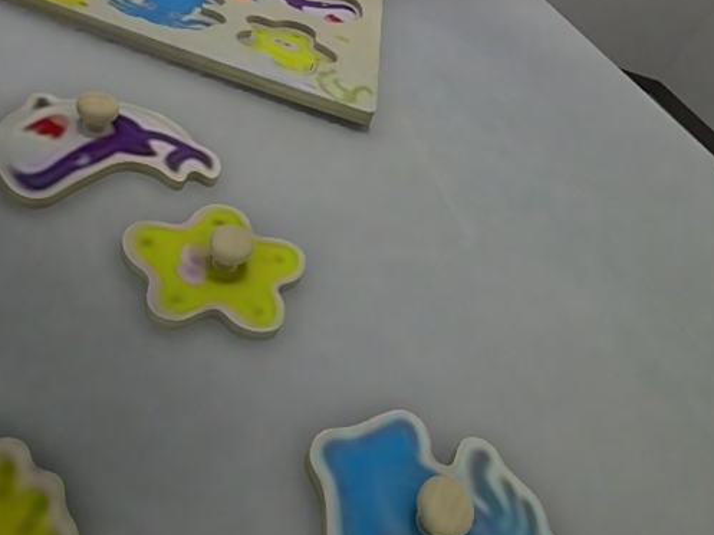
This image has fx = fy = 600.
Find the depth of the spot at pixel (437, 517). (in cm) Answer: 13.2
Between the spot at pixel (289, 66) and the spot at pixel (259, 380), which is at greater depth? Answer: spot at pixel (289, 66)
How far into the scene is the spot at pixel (144, 284), counting from the camera (cm)? Answer: 16.0
Find the depth of the spot at pixel (697, 337). (in cm) Answer: 24.1
Which one's further back, the spot at pixel (194, 394) or the spot at pixel (635, 291)? Answer: spot at pixel (635, 291)
If I drew a straight line from the spot at pixel (697, 337) to the spot at pixel (259, 380), how long would it be (cm)? Answer: 18.1
Tell me the distance between the spot at pixel (194, 394) and the spot at pixel (144, 284). (in cm) Answer: 3.4
